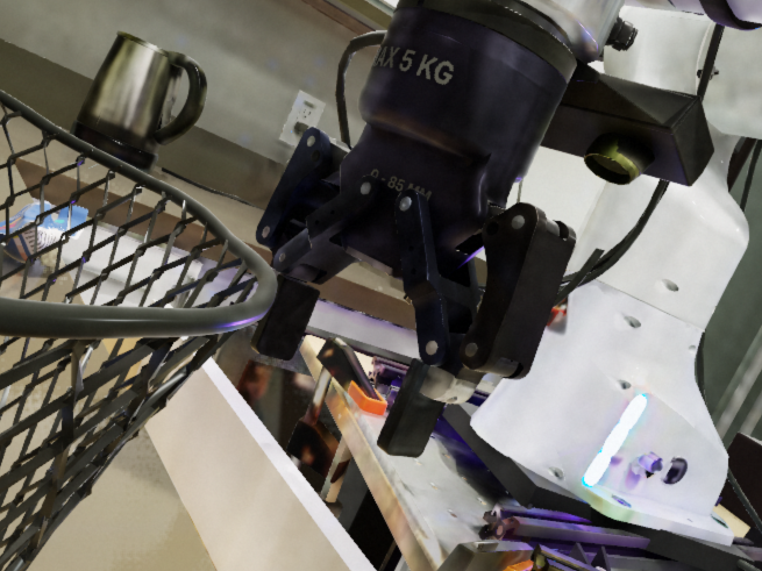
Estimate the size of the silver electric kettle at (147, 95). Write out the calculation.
Real size ~ 18.0 cm
Endpoints: (97, 73), (198, 118)
Apparent size = sqrt((198 - 97)**2 + (118 - 73)**2) = 111 px
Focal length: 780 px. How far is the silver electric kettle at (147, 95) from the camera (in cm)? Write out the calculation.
Distance = focal length * real size / apparent size = 780 * 18.0 / 111 = 126.5 cm
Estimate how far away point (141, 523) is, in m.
0.261
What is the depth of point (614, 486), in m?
0.561
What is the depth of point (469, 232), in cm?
28.8
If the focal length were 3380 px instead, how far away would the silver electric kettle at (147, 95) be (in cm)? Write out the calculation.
Distance = focal length * real size / apparent size = 3380 * 18.0 / 111 = 548.1 cm
